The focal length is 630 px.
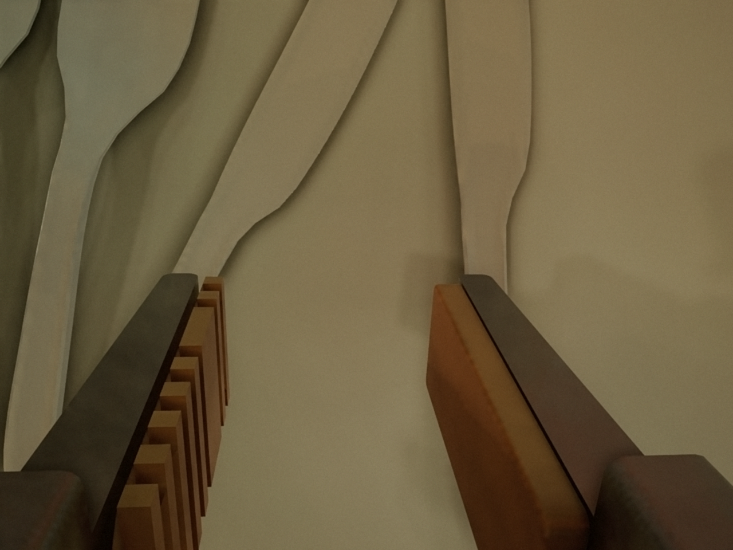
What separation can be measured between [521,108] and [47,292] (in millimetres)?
98

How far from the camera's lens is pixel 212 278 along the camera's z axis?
71mm

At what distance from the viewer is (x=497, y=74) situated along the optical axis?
0.386 ft

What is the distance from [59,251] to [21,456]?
51mm

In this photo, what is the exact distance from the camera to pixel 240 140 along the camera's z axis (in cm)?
12.3

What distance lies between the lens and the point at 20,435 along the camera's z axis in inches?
5.34

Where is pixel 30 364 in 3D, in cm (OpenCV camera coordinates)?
(-6.9, 1.8, 12.9)

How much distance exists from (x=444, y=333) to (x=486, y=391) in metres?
0.02

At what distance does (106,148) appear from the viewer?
0.382 feet

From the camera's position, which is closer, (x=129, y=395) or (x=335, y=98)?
(x=129, y=395)

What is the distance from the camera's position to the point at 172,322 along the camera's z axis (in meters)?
0.06

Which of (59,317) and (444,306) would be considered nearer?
(444,306)

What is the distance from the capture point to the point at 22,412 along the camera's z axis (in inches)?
5.25

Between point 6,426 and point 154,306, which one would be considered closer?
point 154,306

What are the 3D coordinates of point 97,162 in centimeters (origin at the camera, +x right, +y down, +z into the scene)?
(-4.9, -2.1, 11.6)

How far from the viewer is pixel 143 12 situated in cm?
11.8
